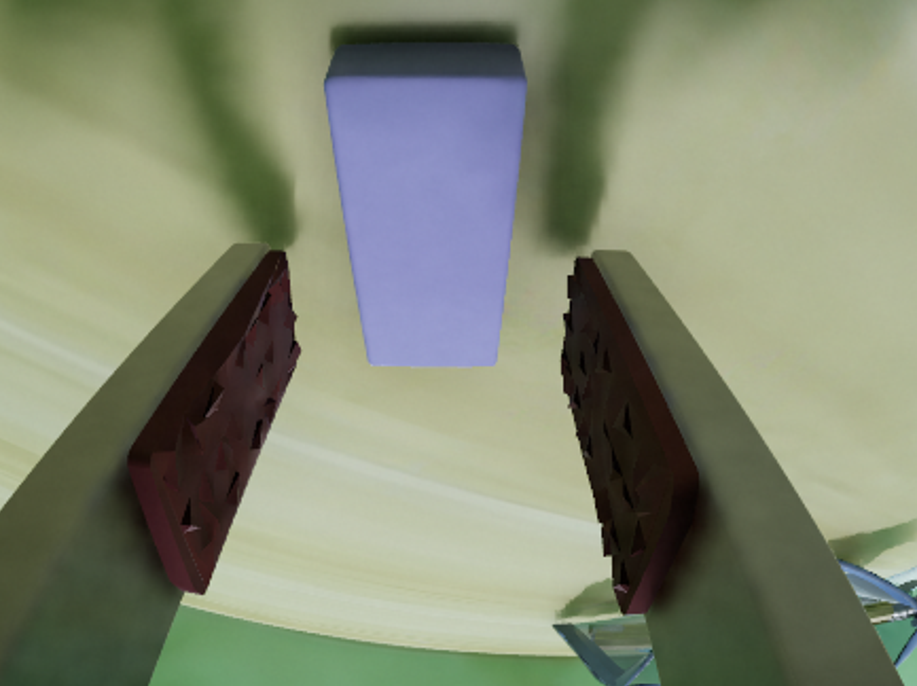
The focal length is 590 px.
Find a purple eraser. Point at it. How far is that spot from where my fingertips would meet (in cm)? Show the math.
Where the fingertips would meet: at (428, 311), depth ≈ 7.6 cm
Purple eraser: at (445, 261), depth ≈ 7.7 cm
Ahead = object depth - fingertip depth = 7.7 - 7.6 = 0.1 cm
Right of the fingertips ≈ 0.2 cm
Down from the fingertips ≈ -0.6 cm
Straight-line distance = √(ahead² + right² + down²) = √(0.1² + 0.2² + (-0.6)²) = 0.6 cm
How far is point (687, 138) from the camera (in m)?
0.071
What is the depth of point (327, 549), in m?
0.211
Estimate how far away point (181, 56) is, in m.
0.064
